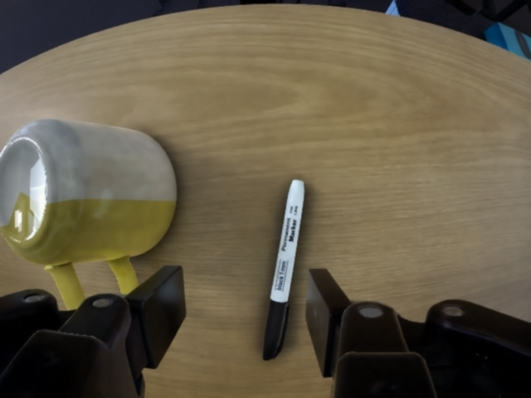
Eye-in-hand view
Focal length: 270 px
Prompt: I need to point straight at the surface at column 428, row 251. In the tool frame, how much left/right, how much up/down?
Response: 14.2 centimeters to the right and 1.1 centimeters down

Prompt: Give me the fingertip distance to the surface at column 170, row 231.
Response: 11.1 centimeters

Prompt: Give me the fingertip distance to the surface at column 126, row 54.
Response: 21.8 centimeters

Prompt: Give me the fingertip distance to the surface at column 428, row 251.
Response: 16.8 centimeters

